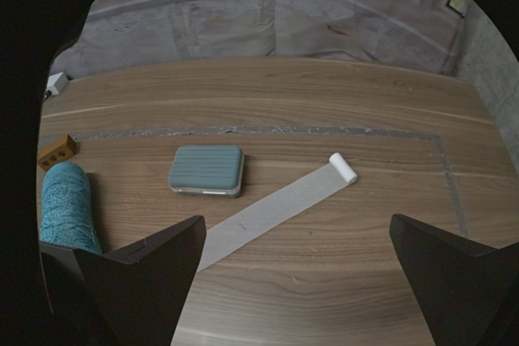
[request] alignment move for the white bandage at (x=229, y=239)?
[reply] left by 9.0 centimeters and down by 14.7 centimeters
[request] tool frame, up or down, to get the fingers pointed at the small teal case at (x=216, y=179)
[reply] down
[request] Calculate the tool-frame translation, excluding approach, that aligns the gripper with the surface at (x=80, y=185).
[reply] left by 37.0 centimeters and down by 6.5 centimeters
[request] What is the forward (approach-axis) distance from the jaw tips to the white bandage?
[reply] around 22.5 centimeters
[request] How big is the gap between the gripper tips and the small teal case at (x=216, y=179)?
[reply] around 28.9 centimeters
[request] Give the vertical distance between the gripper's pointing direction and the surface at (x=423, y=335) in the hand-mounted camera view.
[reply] down by 25.3 centimeters
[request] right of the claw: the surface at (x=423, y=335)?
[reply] yes
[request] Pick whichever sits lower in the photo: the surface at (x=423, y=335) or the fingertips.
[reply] the surface at (x=423, y=335)
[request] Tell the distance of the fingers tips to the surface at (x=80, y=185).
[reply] around 44.6 centimeters
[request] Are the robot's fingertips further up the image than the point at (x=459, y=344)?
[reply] yes
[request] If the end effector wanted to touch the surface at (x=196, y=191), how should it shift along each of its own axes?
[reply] left by 14.7 centimeters, down by 8.7 centimeters and forward by 26.9 centimeters
